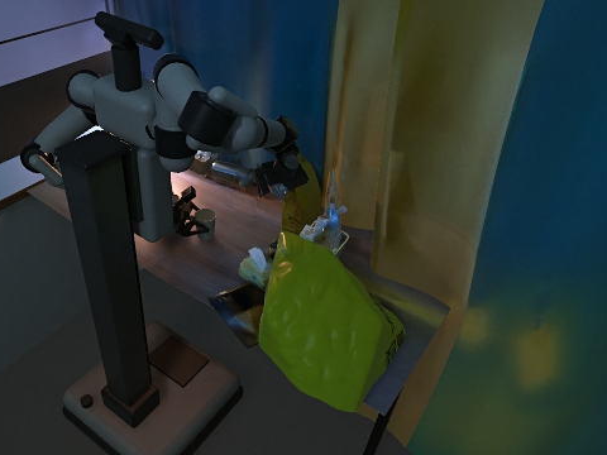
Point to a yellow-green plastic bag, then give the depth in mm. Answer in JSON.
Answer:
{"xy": [302, 309], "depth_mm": 1216}

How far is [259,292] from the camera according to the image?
144.5 centimetres

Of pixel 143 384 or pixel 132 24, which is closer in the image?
pixel 132 24

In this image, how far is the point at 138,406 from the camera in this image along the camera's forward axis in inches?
64.72

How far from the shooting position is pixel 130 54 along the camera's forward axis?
41.76 inches

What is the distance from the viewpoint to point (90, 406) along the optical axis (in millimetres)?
1702

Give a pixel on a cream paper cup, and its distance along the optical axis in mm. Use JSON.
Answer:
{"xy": [210, 215], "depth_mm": 1625}

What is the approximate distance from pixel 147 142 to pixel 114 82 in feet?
0.515

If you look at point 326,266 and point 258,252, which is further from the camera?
point 258,252

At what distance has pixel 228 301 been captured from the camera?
55.27 inches

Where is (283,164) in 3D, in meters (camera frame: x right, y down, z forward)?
(-0.047, -0.151, 1.218)

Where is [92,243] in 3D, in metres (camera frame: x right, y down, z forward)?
(-0.514, 0.039, 1.203)

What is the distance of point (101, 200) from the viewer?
1.132 meters

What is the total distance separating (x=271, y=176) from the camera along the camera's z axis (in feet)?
4.089

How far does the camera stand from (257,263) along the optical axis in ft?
4.806

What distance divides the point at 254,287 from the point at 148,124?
1.882 feet

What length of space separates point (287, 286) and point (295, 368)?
19.5 cm

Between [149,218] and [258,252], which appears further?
[258,252]

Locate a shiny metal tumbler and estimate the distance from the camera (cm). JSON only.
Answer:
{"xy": [233, 173], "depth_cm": 185.4}

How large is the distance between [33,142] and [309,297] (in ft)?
2.810
